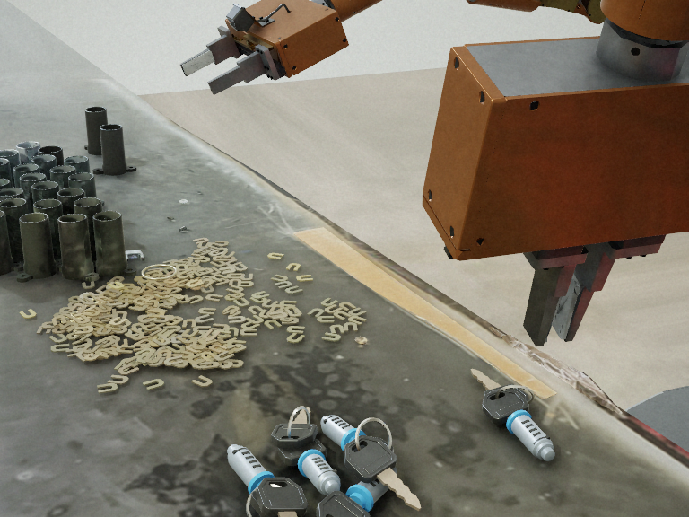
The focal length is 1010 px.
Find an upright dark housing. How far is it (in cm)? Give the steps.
Pixel: (110, 265)
Opposite edges: (114, 211), (114, 276)
Span in pixels = 276 - 211 = 65 px
Real span ≈ 4.9 cm
Depth = focal length · real span / span in pixels = 1010 · 4.9 / 65 = 76.1 cm
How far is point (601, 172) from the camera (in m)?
0.432
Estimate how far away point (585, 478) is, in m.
0.538
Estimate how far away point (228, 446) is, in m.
0.561
